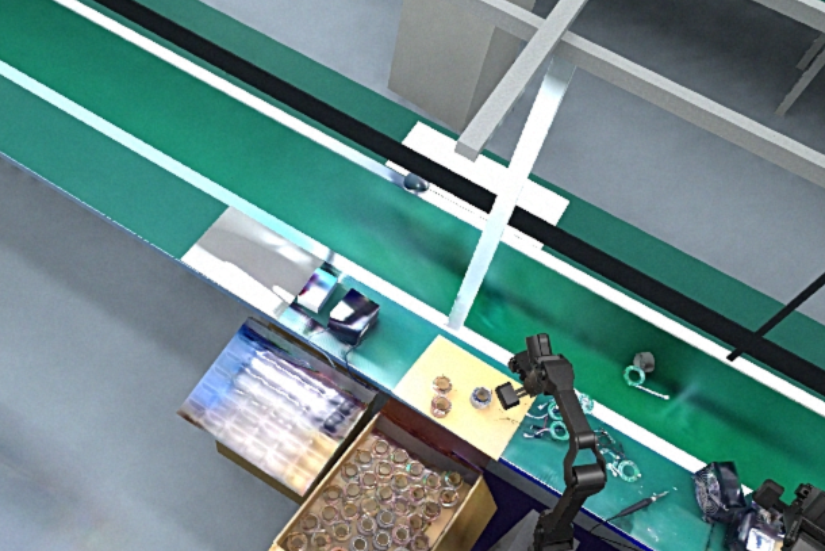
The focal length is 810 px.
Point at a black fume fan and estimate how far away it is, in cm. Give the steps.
Position in the image: (720, 494)
Edge pixels: (711, 463), (726, 515)
Size in pixels = sqrt((726 - 711)^2 + (515 - 463)^2) = 54 px
Actual size ≈ 14.0 cm
Depth = focal length * actual size / size in pixels = 810 * 14.0 / 54 = 210.0 cm
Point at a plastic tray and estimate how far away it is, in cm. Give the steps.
Position in the image: (277, 406)
Edge pixels: (215, 360), (340, 444)
Size in pixels = sqrt((340 - 215)^2 + (444 - 360)^2) = 151 px
Actual size ≈ 44.7 cm
Depth = focal length * actual size / size in pixels = 810 * 44.7 / 151 = 239.8 cm
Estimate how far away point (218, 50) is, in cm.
257.2
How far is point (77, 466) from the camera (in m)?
2.775
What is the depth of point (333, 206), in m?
2.511
